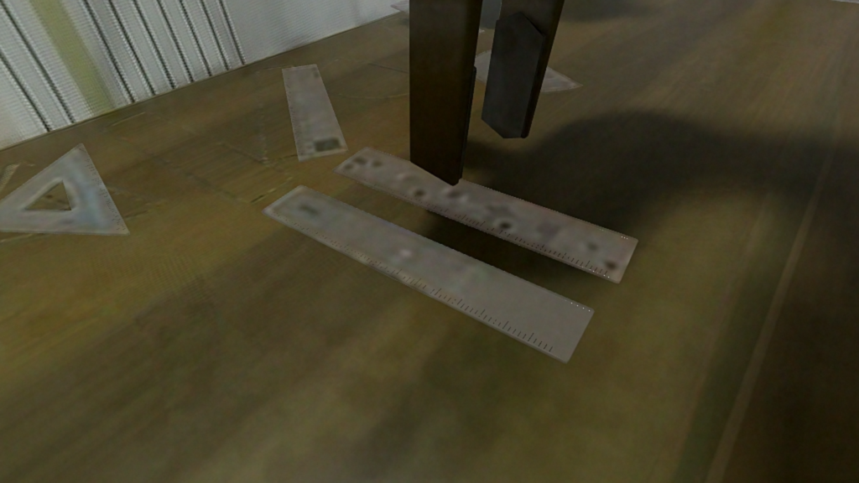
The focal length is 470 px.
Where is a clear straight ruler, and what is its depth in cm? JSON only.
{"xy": [307, 84], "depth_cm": 36.0}
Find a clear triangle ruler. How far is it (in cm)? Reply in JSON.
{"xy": [86, 194], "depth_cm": 25.1}
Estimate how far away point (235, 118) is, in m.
0.324
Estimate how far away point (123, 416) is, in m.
0.152
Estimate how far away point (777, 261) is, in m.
0.195
